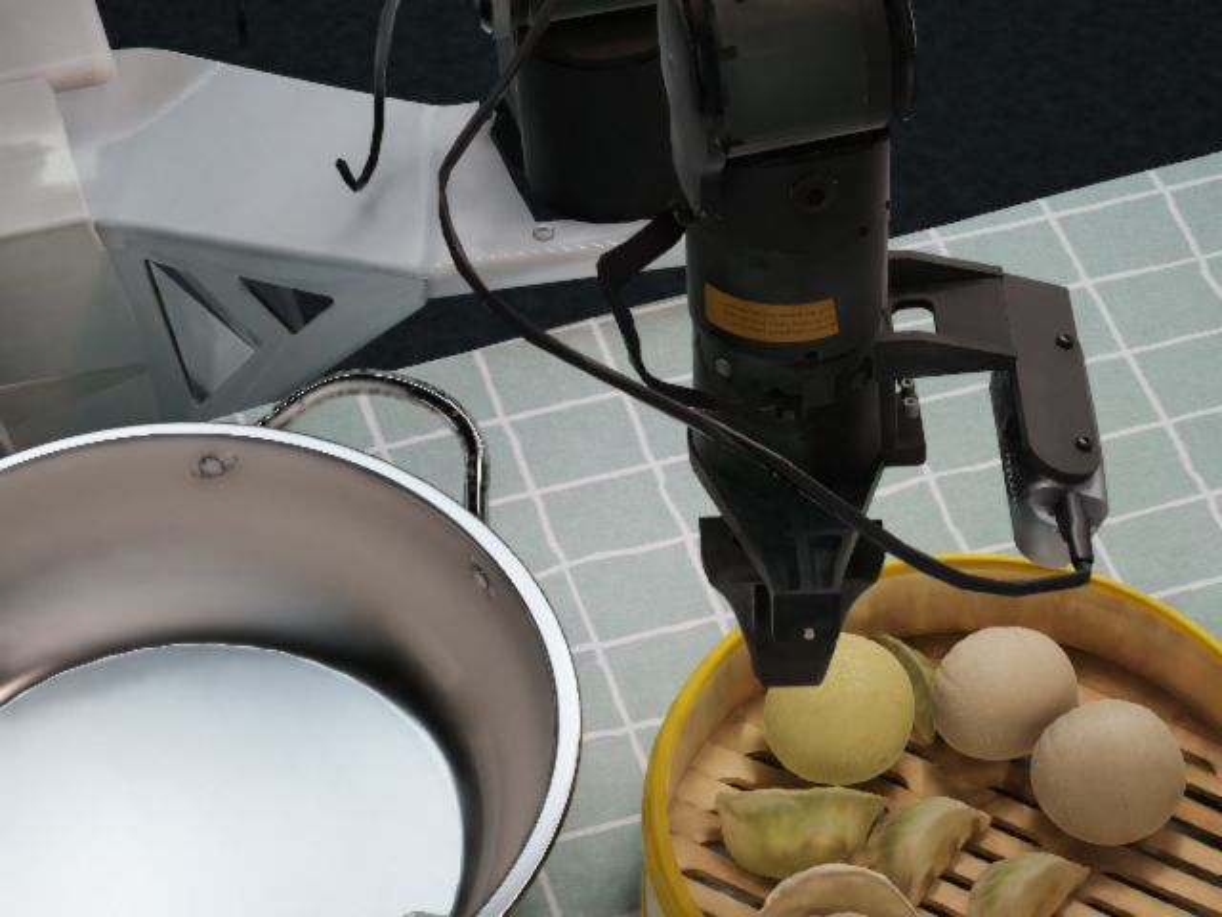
how wide is the bun at (1106,776), more than 0.03 m? Return a boolean.
=> True
